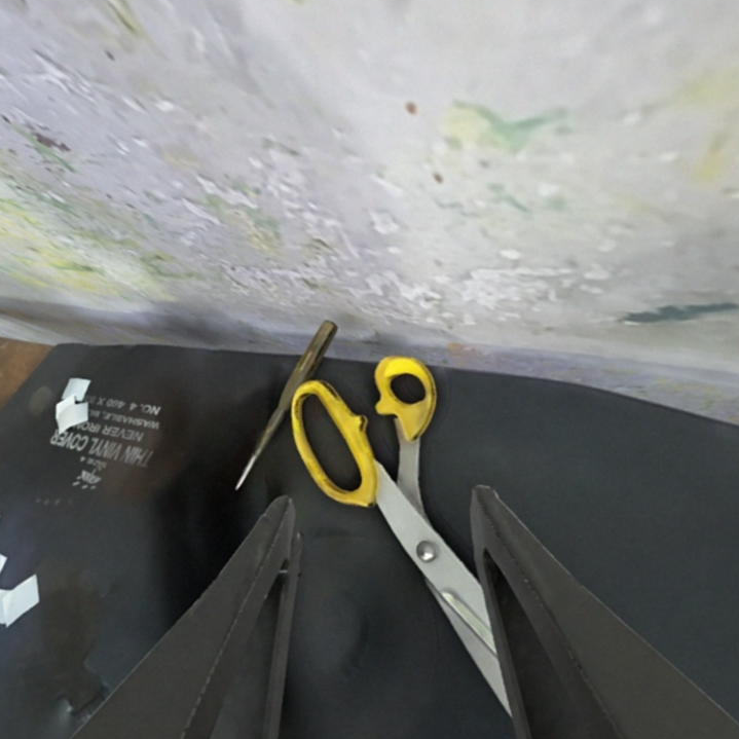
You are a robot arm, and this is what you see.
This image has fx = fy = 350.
What's the distance from my viewpoint to the surface at <523, 243> in inches? Answer in JSON.
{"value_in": 5.9}
What is the distance between the camera and the yellow handled scissors at <406, 520> in inches? Answer in JSON.
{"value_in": 7.9}
What distance separates the surface at <320, 141> from the camera in inches? Answer in JSON.
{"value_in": 5.0}
The surface at <310, 354> and the surface at <334, 549>: which one is nearer to the camera? Answer in JSON.
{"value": "surface at <334, 549>"}
Along the viewing direction, how far away is the surface at <551, 107> in inches? Answer in JSON.
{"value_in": 3.8}
